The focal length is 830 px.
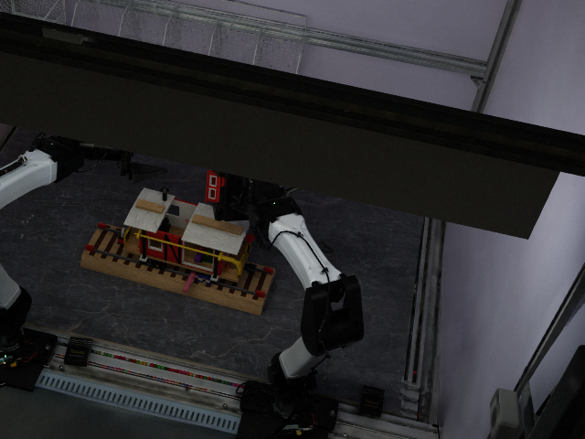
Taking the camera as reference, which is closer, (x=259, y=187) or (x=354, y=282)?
(x=354, y=282)

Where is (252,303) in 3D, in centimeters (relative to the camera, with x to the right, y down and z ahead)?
(-9.0, 18.9, 186.8)

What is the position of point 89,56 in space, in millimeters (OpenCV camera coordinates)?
(-210, -169, 856)

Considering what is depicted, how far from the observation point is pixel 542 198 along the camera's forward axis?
870mm

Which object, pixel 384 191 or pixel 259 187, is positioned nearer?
pixel 384 191

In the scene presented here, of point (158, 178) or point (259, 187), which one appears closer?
point (259, 187)

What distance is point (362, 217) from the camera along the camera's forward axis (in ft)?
6.997

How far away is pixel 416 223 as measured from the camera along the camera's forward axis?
2.141 meters

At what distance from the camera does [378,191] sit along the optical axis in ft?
2.978

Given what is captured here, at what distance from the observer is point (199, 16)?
1.990 m

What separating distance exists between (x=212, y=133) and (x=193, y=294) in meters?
1.035

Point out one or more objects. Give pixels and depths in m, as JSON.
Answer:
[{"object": "small black box", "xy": [75, 348], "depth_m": 1.739}, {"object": "short roof", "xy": [151, 205], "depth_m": 1.810}, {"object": "wall", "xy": [176, 254], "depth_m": 1.817}, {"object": "white mesh basket", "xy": [62, 23], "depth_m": 2.045}]

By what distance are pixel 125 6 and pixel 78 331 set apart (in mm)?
790

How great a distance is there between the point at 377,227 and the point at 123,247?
0.650m

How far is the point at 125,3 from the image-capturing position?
2.009 m

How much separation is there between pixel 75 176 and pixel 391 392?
3.172ft

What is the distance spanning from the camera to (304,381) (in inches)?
61.98

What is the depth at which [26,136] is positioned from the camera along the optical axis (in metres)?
2.197
